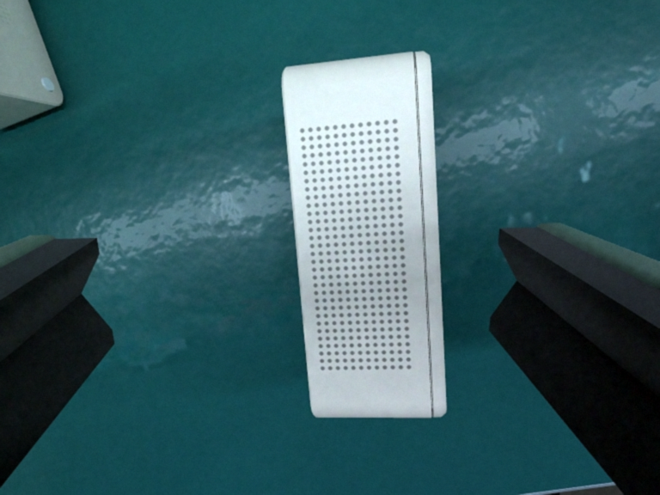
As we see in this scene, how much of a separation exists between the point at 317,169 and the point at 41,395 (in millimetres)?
119

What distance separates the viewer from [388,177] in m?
0.164

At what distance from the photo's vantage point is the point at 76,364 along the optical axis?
0.245 feet

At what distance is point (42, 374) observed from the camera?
0.068 m

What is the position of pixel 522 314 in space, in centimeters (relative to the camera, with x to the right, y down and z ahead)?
(3.5, 1.2, 8.2)

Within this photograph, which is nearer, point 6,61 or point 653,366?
point 653,366

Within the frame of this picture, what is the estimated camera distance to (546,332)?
0.075 meters

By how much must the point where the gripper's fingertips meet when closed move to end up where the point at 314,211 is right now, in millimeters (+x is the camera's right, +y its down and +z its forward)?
(0, -17, 71)

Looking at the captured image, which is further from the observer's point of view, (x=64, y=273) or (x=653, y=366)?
(x=64, y=273)

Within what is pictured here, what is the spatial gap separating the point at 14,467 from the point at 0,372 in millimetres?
12

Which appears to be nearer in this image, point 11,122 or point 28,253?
point 28,253

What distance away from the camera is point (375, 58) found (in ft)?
0.534

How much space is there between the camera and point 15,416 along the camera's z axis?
0.198ft

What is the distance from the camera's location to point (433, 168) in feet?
0.533

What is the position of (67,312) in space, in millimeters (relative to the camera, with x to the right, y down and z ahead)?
(-45, 11, 79)

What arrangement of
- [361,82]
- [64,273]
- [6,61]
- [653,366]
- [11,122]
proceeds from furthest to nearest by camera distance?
[11,122]
[6,61]
[361,82]
[64,273]
[653,366]

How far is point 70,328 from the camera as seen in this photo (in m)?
0.078

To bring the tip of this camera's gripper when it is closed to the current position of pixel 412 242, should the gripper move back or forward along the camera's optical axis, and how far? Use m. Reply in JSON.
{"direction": "forward", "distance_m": 0.068}

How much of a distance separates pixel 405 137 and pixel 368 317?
68 millimetres

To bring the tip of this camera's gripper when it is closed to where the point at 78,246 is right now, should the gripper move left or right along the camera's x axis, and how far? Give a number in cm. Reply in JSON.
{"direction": "left", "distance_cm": 3.7}

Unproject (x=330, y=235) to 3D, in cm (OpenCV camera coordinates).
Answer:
(0.0, -0.4, 17.1)

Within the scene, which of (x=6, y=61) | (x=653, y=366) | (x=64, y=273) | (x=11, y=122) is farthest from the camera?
(x=11, y=122)

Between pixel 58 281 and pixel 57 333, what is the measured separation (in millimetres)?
11

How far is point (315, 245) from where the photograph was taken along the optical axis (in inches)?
6.78

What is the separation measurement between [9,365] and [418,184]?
0.430ft

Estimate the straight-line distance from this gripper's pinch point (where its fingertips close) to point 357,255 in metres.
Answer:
0.073

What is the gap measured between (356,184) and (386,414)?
9.1 cm
